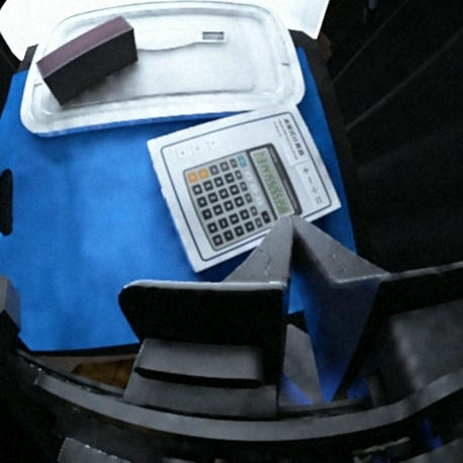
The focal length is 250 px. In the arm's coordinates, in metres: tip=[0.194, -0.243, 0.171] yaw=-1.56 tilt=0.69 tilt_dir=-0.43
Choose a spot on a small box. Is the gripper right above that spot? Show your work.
Small box: pixel (64, 82)
Spot straight below the gripper: (231, 239)
Offset right in the image ≈ -0.201 m
Offset up in the image ≈ 0.171 m
Image right, in the arm's axes = (cos(yaw), sin(yaw)) = (cos(-1.56), sin(-1.56)) = (0.011, -1.000)
Image up, in the arm's axes = (-sin(yaw), cos(yaw)) = (1.000, 0.011)
Move = offset right · image right + offset up · image up = -0.201 · (0.011, -1.000) + 0.171 · (1.000, 0.011) = (0.169, 0.203) m
Target = tip + move = (0.194, -0.243) + (0.169, 0.203) = (0.363, -0.040) m
Distance to move = √(0.169² + 0.203²) = 0.264 m
Lined up (within 0.02 m)? 0.264 ≥ 0.02, so no
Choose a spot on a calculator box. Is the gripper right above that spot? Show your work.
Calculator box: pixel (194, 167)
Spot straight below the gripper: (231, 239)
Offset right in the image ≈ -0.036 m
Offset up in the image ≈ 0.070 m
Image right, in the arm's axes = (cos(yaw), sin(yaw)) = (cos(-1.56), sin(-1.56)) = (0.011, -1.000)
Image up, in the arm's axes = (-sin(yaw), cos(yaw)) = (1.000, 0.011)
Move = offset right · image right + offset up · image up = -0.036 · (0.011, -1.000) + 0.070 · (1.000, 0.011) = (0.070, 0.037) m
Target = tip + move = (0.194, -0.243) + (0.070, 0.037) = (0.264, -0.206) m
Distance to move = √(0.070² + 0.037²) = 0.079 m
Lined up (within 0.02 m)? 0.079 ≥ 0.02, so no
